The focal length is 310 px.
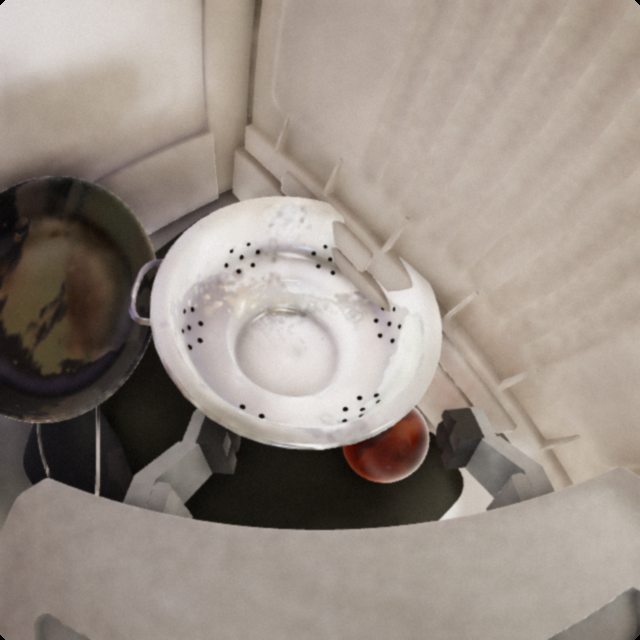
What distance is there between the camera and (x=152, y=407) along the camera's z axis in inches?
5.11

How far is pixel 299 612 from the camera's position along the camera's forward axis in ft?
0.134

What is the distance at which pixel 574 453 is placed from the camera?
0.298ft

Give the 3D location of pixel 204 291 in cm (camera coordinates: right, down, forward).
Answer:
(-4.8, -1.2, 12.2)

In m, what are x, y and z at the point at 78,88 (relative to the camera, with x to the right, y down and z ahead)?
(-0.094, -0.090, 0.069)

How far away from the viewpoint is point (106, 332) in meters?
0.103

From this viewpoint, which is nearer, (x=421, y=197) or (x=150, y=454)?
(x=421, y=197)

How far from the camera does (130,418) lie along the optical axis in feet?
0.411

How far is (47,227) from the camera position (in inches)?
3.53

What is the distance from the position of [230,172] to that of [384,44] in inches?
5.25

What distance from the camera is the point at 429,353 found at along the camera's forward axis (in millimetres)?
99

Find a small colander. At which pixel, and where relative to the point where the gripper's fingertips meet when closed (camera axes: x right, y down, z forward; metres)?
[276, 321], offset (-0.029, -0.037, 0.040)

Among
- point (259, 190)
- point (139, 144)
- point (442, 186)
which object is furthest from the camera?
point (259, 190)

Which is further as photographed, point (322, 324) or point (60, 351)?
point (322, 324)

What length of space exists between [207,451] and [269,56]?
0.161 meters

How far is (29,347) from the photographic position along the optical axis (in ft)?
0.265

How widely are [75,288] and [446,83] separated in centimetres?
14.8

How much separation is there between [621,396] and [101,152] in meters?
0.226
